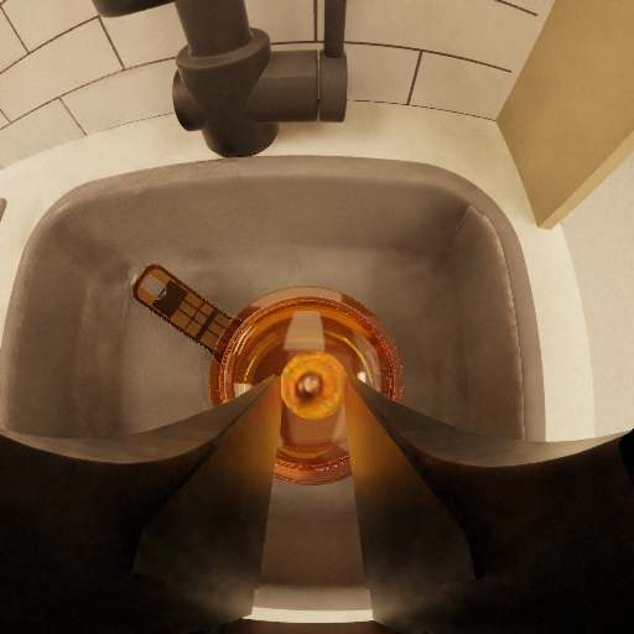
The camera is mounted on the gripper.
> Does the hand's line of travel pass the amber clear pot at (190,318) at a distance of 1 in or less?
no
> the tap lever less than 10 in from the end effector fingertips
yes
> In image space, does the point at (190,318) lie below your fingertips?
no
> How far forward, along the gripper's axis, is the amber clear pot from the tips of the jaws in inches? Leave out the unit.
1.5
